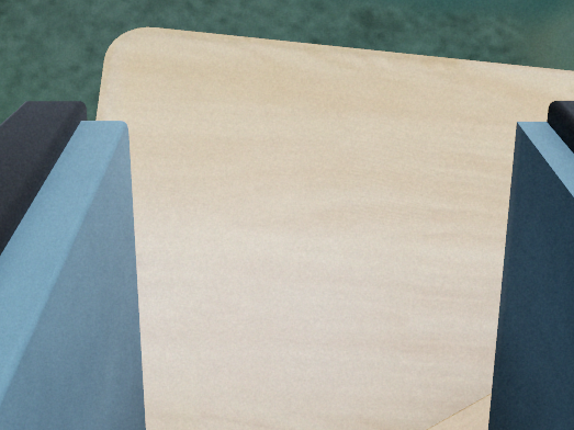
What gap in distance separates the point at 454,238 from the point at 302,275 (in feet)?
0.306

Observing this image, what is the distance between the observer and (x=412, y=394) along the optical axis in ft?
1.765

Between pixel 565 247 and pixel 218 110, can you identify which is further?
pixel 218 110

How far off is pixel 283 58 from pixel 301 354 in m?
0.191

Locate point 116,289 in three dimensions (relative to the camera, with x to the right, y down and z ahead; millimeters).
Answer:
(-11, 5, 62)

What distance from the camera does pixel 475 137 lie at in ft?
2.018

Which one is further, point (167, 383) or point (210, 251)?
point (210, 251)

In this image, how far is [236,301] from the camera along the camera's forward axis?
1.800ft

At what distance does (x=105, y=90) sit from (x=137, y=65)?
2.6 centimetres

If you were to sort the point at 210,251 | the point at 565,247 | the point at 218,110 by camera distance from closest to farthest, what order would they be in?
the point at 565,247 < the point at 210,251 < the point at 218,110

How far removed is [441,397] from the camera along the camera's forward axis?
539 mm

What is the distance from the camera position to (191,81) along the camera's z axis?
1.991 ft

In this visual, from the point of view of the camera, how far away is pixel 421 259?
574mm

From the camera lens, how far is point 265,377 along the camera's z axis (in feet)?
1.744

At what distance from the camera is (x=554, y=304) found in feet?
0.193

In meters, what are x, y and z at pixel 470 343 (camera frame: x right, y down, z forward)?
(0.101, 0.071, 0.555)

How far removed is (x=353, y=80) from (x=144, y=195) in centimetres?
15.1

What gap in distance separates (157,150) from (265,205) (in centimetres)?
7.0

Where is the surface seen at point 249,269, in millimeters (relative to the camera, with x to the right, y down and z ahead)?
(-21, 30, 558)

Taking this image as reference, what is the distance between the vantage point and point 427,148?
23.91 inches

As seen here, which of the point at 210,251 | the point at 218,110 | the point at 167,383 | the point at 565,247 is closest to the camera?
the point at 565,247

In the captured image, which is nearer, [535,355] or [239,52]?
[535,355]

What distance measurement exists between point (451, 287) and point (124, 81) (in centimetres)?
22.7
